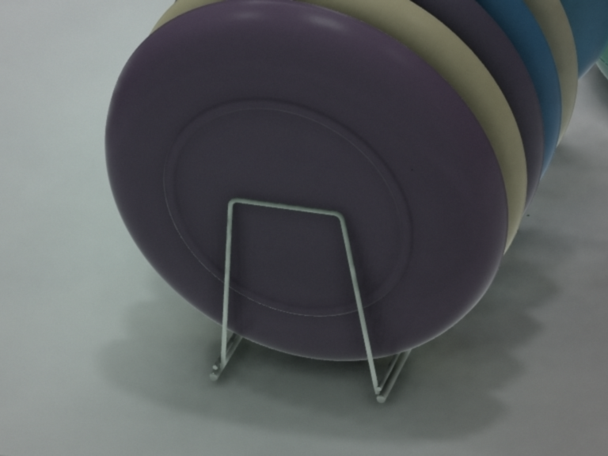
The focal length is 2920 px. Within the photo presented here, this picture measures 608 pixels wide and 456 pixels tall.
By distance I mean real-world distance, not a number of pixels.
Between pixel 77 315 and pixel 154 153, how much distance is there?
138 millimetres

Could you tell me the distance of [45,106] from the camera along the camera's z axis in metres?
1.647

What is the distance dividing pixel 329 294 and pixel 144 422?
0.106m

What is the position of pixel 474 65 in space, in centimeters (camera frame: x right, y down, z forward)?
(7.7, -7.4, 132.0)

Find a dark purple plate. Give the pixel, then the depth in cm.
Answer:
(298, 82), 129.2 cm

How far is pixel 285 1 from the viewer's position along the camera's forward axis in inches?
51.01

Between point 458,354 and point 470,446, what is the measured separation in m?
0.079

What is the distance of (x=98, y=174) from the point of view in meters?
1.575

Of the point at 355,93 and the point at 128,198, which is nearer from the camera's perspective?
the point at 355,93

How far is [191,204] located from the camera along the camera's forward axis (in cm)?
135.6

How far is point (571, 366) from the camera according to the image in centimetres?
138.8

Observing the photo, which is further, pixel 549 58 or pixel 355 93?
pixel 549 58

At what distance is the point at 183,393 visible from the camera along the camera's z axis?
1.385 metres

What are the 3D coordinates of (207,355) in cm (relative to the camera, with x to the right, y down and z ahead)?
(-4.7, 6.2, 141.3)

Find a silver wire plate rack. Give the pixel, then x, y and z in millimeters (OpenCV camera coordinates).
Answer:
[397, 359], at (44, 62, 1387)

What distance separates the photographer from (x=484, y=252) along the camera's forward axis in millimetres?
1321

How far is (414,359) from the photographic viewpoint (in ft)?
4.596

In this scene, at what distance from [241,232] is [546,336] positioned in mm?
165
